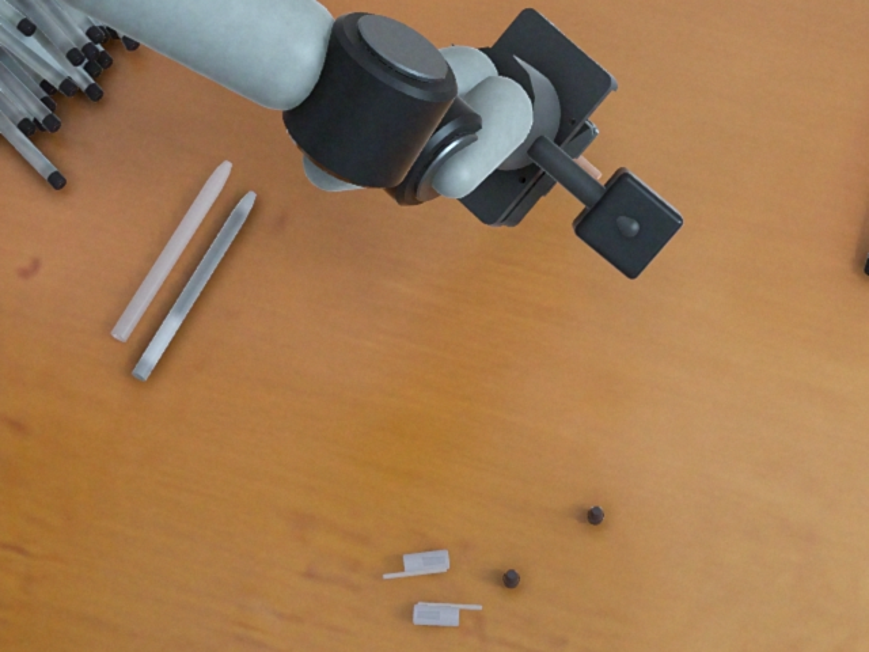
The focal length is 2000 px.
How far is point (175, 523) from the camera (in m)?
1.088
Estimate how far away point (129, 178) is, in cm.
117.5
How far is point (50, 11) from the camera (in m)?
1.204
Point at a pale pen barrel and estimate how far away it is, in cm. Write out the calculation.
Pixel: (126, 326)
Edges: (116, 339), (228, 161)
Size in pixels = sqrt((228 - 116)^2 + (339 - 161)^2) = 210 px
Physical size ≈ 12.7 cm
Depth = focal length * physical size / size in pixels = 2000 * 12.7 / 210 = 121.0 cm
